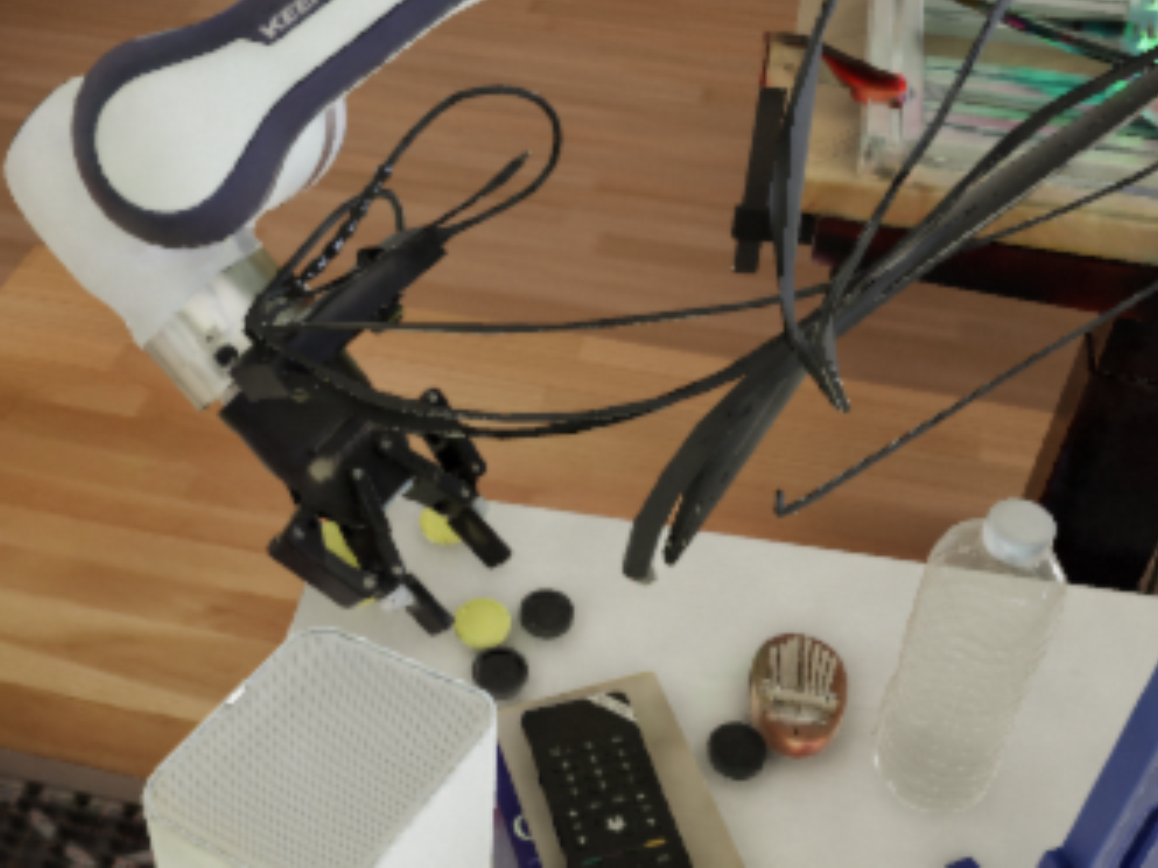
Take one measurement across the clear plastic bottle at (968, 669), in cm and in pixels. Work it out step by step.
Physical span ≈ 6.0 cm
Opposite edges: (900, 647), (1027, 689)
Span in the image = √((1027 − 900)² + (689 − 647)²) = 134 px
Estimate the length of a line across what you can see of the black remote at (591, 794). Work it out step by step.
Physical span ≈ 5.5 cm
Opposite edges: (550, 808), (655, 773)
Span in the image = √((655 − 550)² + (808 − 773)²) = 111 px
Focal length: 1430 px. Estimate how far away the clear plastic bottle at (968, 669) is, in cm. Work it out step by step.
Distance = focal length × physical span / span in the image = 1430 × 6.0 / 134 = 64.0 cm
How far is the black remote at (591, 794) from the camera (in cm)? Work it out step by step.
Distance = focal length × physical span / span in the image = 1430 × 5.5 / 111 = 70.9 cm
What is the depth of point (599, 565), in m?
0.86
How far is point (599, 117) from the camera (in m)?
2.38
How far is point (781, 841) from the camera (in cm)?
72.6
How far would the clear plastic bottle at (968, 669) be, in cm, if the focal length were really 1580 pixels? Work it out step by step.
Distance = focal length × physical span / span in the image = 1580 × 6.0 / 134 = 70.7 cm
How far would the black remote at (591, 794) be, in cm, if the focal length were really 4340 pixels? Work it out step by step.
Distance = focal length × physical span / span in the image = 4340 × 5.5 / 111 = 215.0 cm
